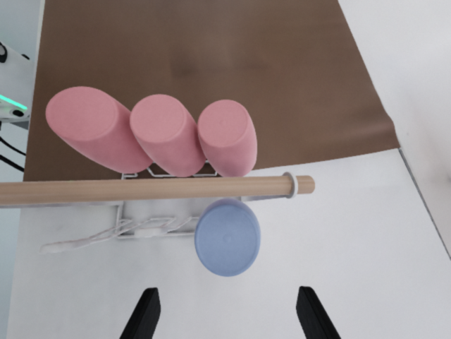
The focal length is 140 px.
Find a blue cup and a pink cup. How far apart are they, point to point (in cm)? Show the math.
Blue cup: pixel (227, 240), depth ≈ 11.1 cm
Pink cup: pixel (116, 146), depth ≈ 14.1 cm
Offset across the image ≈ 13.7 cm
Depth offset = 14.1 - 11.1 = 3.0 cm
Straight-line distance = √(offset across the image² + depth offset²) = √(13.7² + 3.0²) = 14.0 cm
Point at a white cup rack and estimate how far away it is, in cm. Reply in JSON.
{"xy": [289, 186], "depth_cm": 10.3}
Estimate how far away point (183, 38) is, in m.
0.35
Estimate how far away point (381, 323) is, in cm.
25.6
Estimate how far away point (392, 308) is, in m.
0.26
